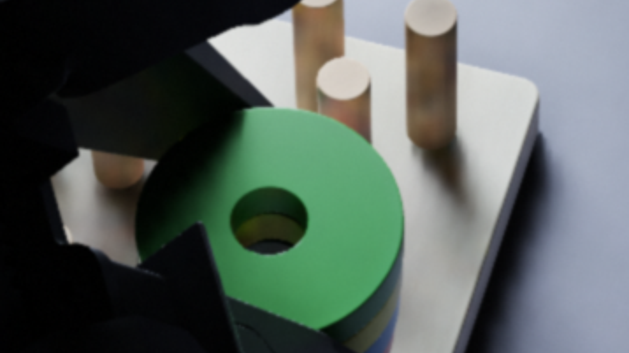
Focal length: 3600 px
Question: How far is the surface at (436, 350) located from the surface at (273, 2)? Answer in centimetres.
Answer: About 16.3 centimetres

Question: How far is the surface at (108, 304) from me, looking through this camera? Answer in centimetres.
Answer: About 51.0 centimetres

Question: Say the depth of the surface at (236, 4). Answer in centimetres.
Answer: About 49.8 centimetres

Question: Quick one: the surface at (273, 2) or the surface at (67, 202), which is farther out from the camera?
Answer: The surface at (67, 202)

Question: Which is further into the scene, the surface at (123, 39) or the surface at (436, 350)?
Answer: The surface at (436, 350)

